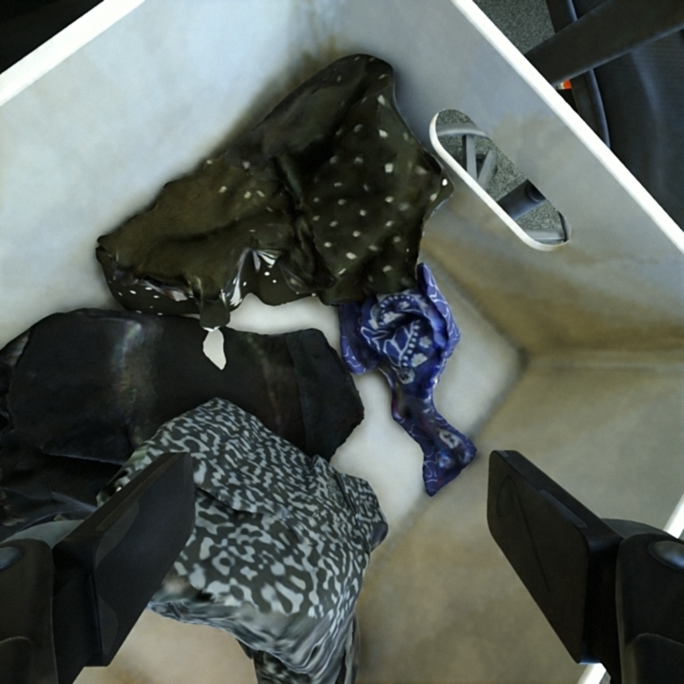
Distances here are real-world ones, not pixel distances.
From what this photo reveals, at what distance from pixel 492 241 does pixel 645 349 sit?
0.109 meters

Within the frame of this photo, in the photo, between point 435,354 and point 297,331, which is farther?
point 297,331

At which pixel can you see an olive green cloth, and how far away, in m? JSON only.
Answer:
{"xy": [264, 218], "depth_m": 0.241}

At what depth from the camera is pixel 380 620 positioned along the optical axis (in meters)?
0.234

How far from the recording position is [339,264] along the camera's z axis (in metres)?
0.229

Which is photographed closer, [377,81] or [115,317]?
[377,81]

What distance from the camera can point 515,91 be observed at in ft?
0.528

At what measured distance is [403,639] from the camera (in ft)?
0.694

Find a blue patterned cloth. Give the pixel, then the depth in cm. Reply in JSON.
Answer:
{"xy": [427, 326], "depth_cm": 24.7}

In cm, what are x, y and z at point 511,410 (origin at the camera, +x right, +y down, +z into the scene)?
(13.1, 5.3, 28.4)

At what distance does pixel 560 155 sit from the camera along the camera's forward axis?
169 millimetres

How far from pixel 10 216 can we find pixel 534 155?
0.228m

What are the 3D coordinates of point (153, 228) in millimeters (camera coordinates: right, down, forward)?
(-106, -64, 208)

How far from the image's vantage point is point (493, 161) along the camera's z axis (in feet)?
3.416

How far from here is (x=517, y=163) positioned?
0.611ft

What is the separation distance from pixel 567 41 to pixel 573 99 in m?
0.129

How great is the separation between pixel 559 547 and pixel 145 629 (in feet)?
0.953

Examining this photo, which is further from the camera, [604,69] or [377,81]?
[604,69]

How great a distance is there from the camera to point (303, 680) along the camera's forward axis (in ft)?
0.522
